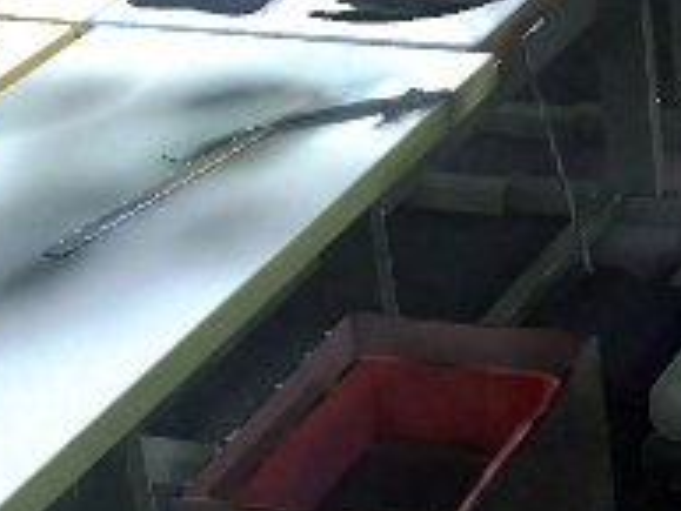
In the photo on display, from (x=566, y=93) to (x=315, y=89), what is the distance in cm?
190.5

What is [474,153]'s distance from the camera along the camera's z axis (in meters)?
4.56

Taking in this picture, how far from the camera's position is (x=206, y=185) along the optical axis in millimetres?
2700

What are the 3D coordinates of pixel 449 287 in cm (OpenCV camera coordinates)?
(17.4, 5.1, 409.8)

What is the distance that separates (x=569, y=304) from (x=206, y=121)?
3.589 ft

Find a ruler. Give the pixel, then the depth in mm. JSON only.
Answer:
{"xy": [181, 177], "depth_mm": 2710}

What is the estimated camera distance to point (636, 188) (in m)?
4.18

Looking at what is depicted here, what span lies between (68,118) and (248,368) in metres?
1.09

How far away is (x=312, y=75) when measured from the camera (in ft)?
9.64

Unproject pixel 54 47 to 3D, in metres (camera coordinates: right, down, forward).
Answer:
(-0.346, -0.252, 3.159)

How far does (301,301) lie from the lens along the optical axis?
4123mm

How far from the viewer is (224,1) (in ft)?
10.37

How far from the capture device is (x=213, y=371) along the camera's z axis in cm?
394.8

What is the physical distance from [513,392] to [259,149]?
545 mm

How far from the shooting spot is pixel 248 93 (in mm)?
2914
